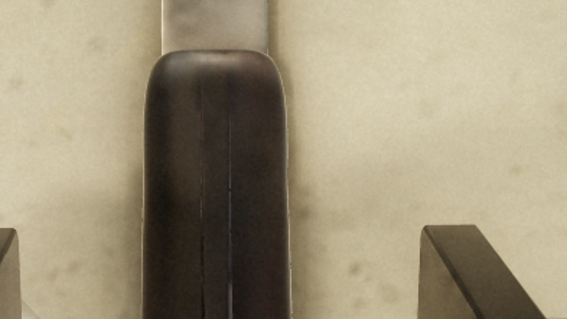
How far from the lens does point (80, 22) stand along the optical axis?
9.40 inches

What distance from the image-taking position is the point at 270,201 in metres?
0.22

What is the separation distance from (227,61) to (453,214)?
5.5cm

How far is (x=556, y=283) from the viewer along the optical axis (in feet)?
0.78

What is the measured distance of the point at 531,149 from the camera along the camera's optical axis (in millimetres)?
241

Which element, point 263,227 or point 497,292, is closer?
point 497,292

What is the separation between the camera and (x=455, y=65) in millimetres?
242

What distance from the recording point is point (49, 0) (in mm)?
239

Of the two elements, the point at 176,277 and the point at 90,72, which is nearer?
the point at 176,277

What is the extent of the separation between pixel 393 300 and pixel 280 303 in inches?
1.06

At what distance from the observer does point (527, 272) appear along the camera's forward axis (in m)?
0.24

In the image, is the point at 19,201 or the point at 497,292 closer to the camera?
the point at 497,292

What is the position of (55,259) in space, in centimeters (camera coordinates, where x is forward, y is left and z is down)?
(23.3, 4.5, 2.0)

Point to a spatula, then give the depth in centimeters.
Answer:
[218, 176], 21.7 centimeters

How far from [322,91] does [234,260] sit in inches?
1.68

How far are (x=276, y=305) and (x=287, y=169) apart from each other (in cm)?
3.1

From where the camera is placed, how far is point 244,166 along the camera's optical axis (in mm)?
219

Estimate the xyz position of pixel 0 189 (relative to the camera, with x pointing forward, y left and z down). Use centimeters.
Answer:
(23.4, 5.6, 0.6)
